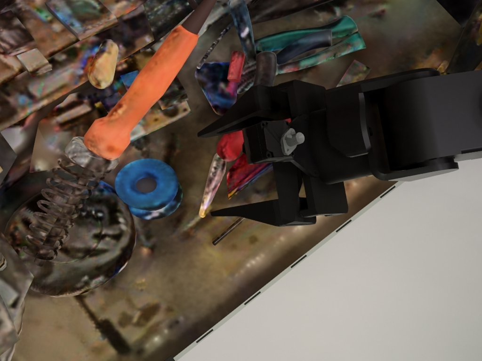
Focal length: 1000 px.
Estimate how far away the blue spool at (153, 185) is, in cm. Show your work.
Real size ≈ 4.8 cm
Edges: (126, 203), (174, 172)
Apparent size = √((174 - 126)² + (203 - 172)²) = 57 px
Depth = focal length · real size / apparent size = 1000 · 4.8 / 57 = 84.2 cm
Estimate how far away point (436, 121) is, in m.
0.70
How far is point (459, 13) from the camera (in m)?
1.58
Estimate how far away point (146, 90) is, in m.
0.72
